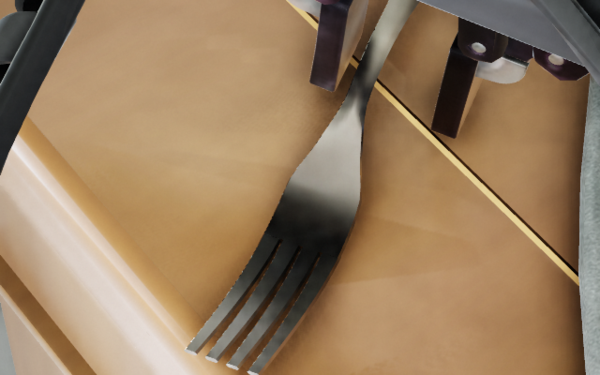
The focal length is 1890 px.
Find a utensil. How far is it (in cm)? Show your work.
Position in the image: (332, 183)
Edge pixels: (294, 171), (359, 209)
Apparent span = sqrt((359 - 294)^2 + (209 - 171)^2) = 75 px
Physical span: about 1.9 cm
Depth = focal length * physical span / apparent span = 1890 * 1.9 / 75 = 47.9 cm
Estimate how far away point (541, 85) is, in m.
0.498
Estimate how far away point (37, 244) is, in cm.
73.4
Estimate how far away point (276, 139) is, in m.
0.487
